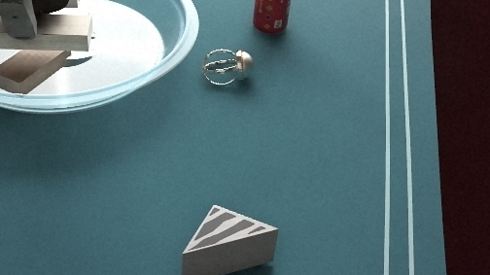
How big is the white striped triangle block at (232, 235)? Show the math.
Real span ≈ 5.4 cm
Edges: (184, 249), (271, 225)
Span in the image = sqrt((271 - 184)^2 + (249 - 225)^2) = 90 px
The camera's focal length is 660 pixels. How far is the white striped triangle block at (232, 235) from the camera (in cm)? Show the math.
Distance from the camera = focal length * real span / span in the image = 660 * 5.4 / 90 = 39.6 cm
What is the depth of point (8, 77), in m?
0.50
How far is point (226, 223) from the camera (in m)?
0.39
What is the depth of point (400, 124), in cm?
52.8
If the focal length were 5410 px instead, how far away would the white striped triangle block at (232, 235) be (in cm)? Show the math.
Distance from the camera = focal length * real span / span in the image = 5410 * 5.4 / 90 = 324.6 cm
